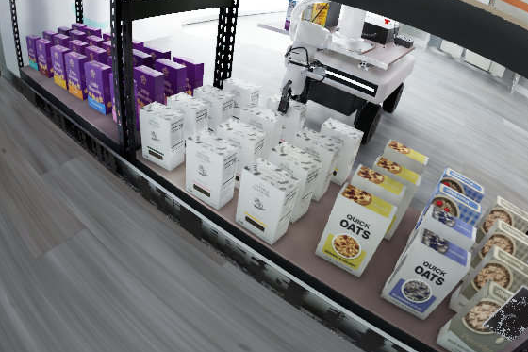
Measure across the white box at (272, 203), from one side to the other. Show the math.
Actual size ≈ 13.6 cm
Opposite edges: (239, 193), (293, 209)
Size in the image = √((293 − 239)² + (209 − 193)²) = 56 px
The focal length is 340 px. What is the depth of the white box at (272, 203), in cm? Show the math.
Distance = focal length × actual size / size in the image = 340 × 13.6 / 56 = 82.6 cm
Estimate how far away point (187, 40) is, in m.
2.453
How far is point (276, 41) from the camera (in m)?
2.688
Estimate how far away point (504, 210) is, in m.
0.712
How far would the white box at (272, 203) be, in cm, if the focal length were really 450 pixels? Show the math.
Distance = focal length × actual size / size in the image = 450 × 13.6 / 56 = 109.3 cm
